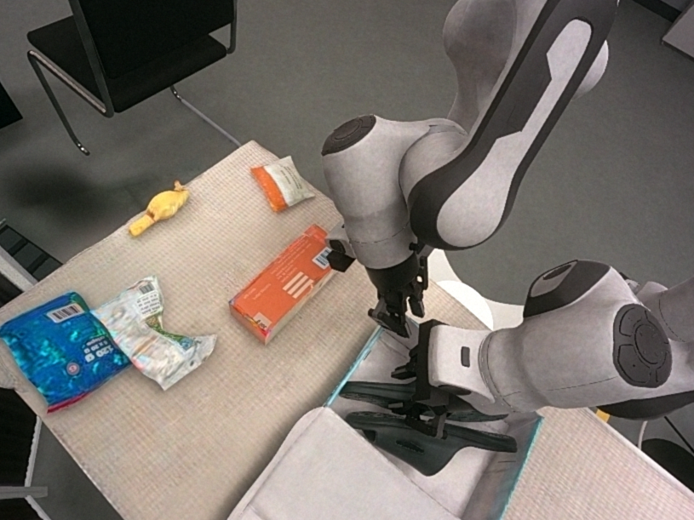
farther of the dark green slide at pixel (433, 450) and the orange box at pixel (280, 285): the orange box
the yellow rubber chicken at pixel (169, 203) distance from pixel (441, 193): 554 mm
closer to viewer the blue snack bag at pixel (68, 346) vs the yellow rubber chicken at pixel (169, 203): the blue snack bag
pixel (173, 1) range from camera: 1068 mm
